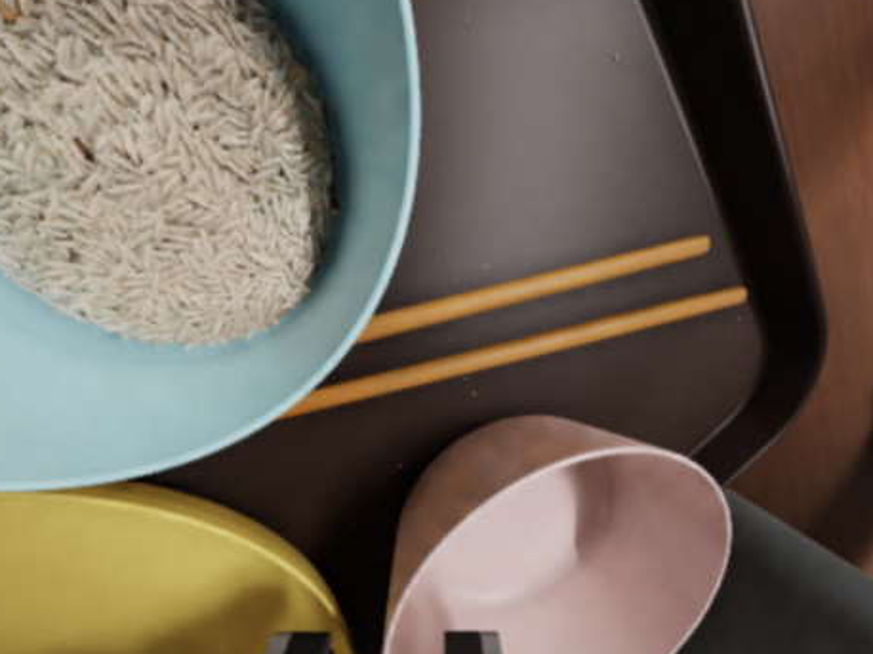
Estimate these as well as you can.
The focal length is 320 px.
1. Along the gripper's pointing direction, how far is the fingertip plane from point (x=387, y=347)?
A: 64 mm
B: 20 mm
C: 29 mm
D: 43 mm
D
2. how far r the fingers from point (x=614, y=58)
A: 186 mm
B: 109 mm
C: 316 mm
A
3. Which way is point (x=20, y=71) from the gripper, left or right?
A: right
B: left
B
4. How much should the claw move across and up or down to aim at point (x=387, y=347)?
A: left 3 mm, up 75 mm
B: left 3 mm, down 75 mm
A
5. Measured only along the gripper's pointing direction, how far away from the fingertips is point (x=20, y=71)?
10 mm
